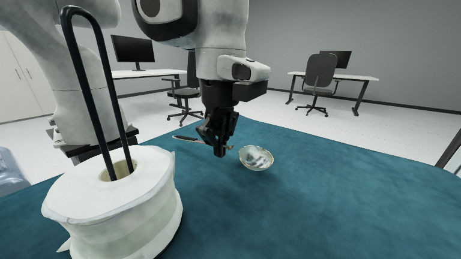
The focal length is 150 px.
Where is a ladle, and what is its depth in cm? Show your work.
Location: (256, 162)
Edges: (238, 152), (271, 163)
Size in pixels = sqrt((271 - 238)**2 + (163 - 152)**2) = 35 px
True size ~ 7.2 cm
Distance from the camera = focal length * true size / size in pixels = 150 * 7.2 / 35 = 30.9 cm
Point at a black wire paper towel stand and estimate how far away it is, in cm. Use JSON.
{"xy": [98, 129], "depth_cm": 14.2}
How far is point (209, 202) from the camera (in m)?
0.27
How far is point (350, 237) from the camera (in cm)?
22.1
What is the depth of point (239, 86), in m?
0.22
